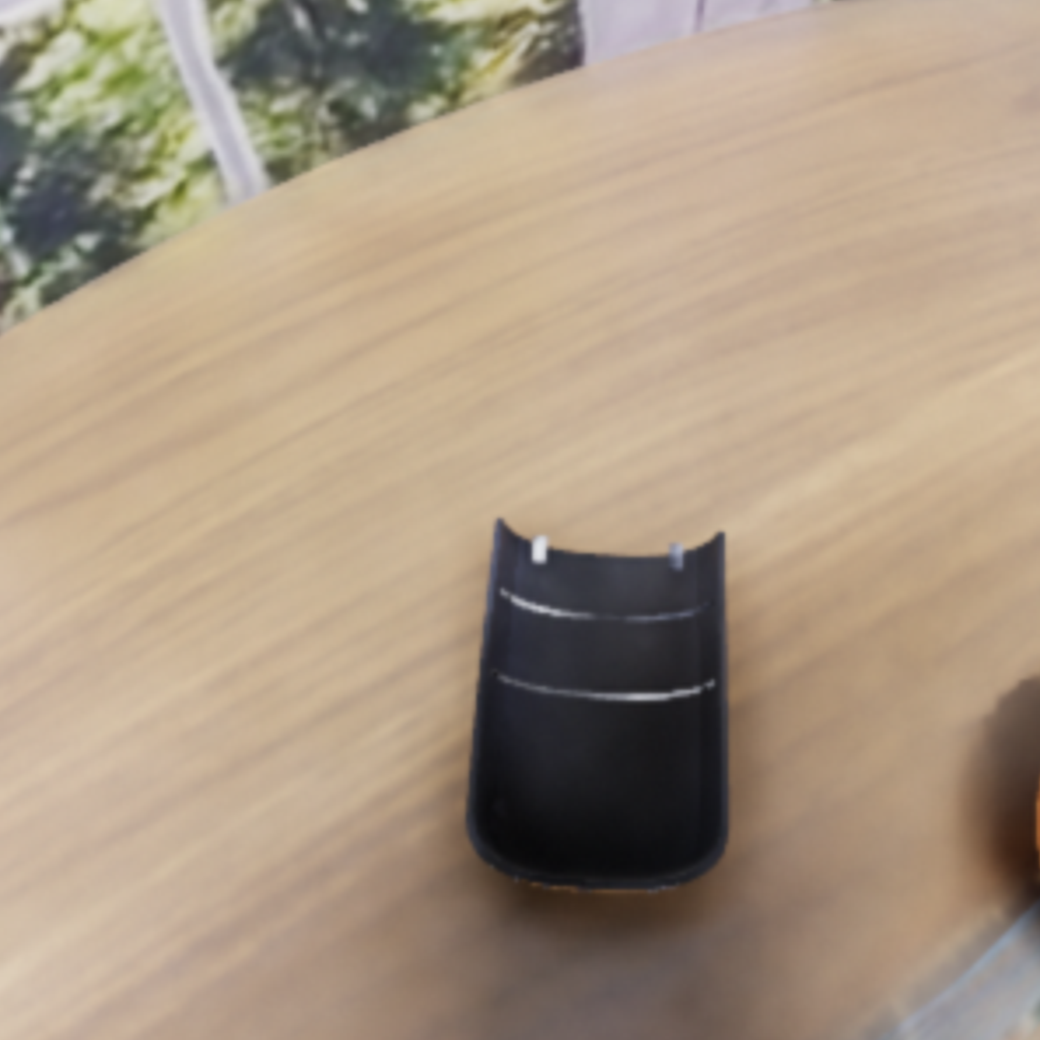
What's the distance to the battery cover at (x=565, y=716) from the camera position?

16.7 centimeters, roughly.

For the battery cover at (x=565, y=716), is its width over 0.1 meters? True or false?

false

